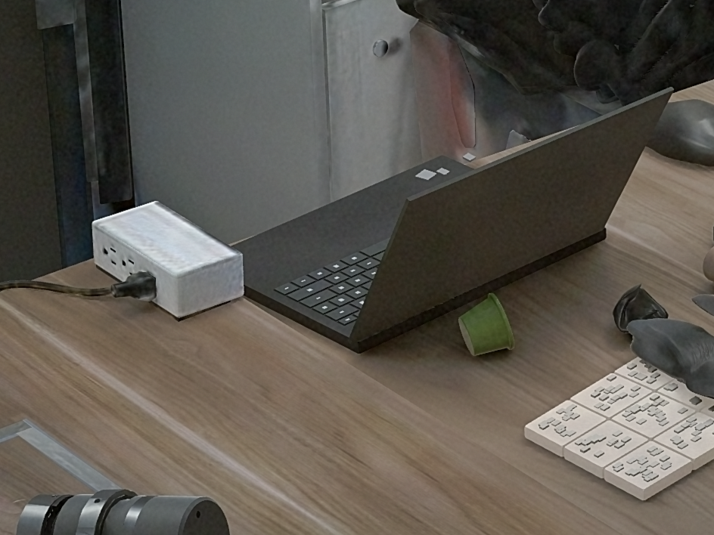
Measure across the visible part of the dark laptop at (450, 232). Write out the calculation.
Real size ≈ 36.6 cm
Endpoints: (272, 309), (643, 149)
Apparent size = √((643 - 272)² + (309 - 149)²) = 404 px
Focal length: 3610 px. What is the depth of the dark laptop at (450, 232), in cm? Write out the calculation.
Distance = focal length · real size / apparent size = 3610 · 36.6 / 404 = 327.0 cm
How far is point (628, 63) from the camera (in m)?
3.965
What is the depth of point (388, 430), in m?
2.991
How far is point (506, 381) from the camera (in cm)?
314.7
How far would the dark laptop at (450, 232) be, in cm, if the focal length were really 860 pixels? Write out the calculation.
Distance = focal length · real size / apparent size = 860 · 36.6 / 404 = 77.9 cm
